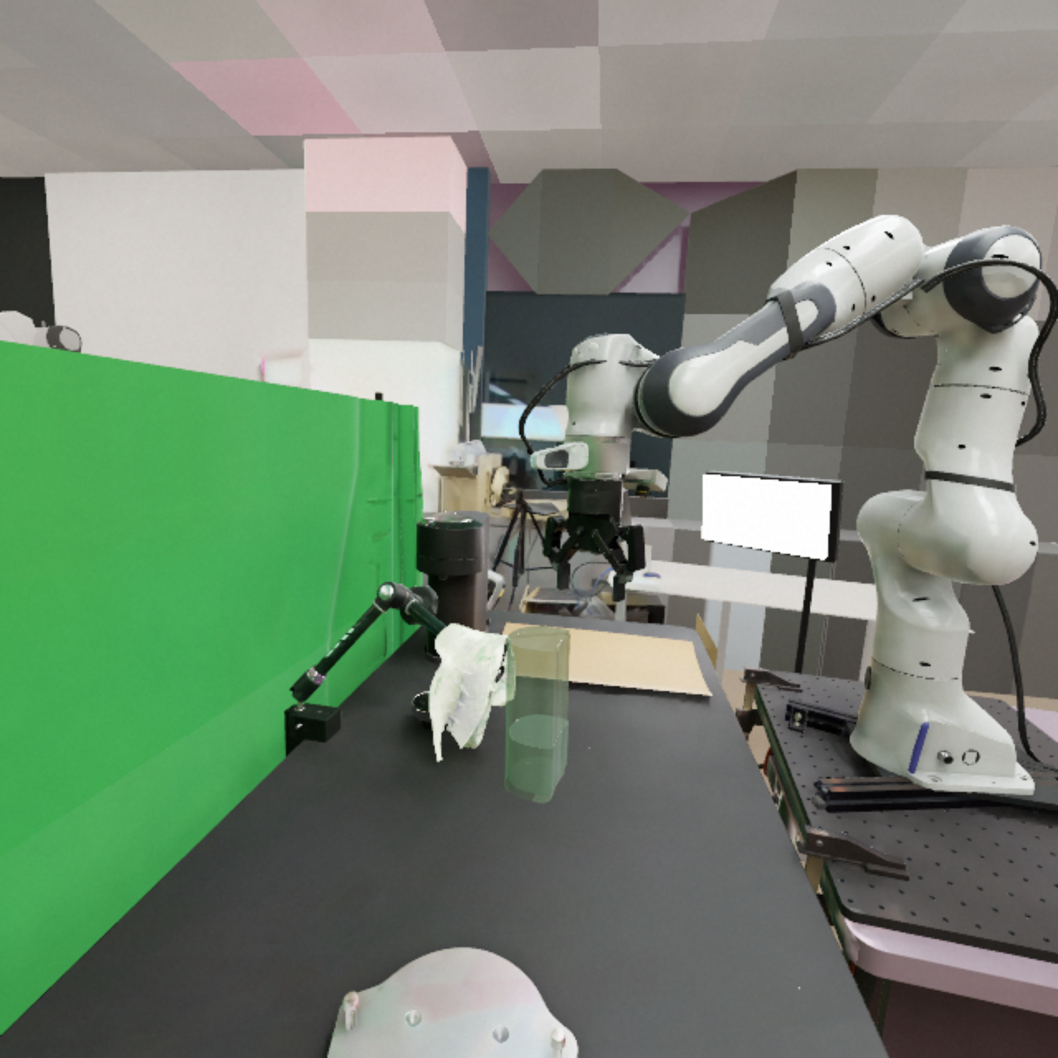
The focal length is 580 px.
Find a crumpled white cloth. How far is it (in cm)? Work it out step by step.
Location: (470, 665)
Edge pixels: (465, 747), (470, 628)
Size in the image = sqrt((470 - 465)^2 + (747 - 628)^2) = 119 px
Actual size ≈ 16.8 cm
Distance = focal length * actual size / size in the image = 580 * 16.8 / 119 = 81.9 cm
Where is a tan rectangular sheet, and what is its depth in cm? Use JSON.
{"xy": [590, 648], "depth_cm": 133.4}
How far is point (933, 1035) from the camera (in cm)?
99.1
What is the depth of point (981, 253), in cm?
66.2
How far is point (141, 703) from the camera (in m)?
0.71
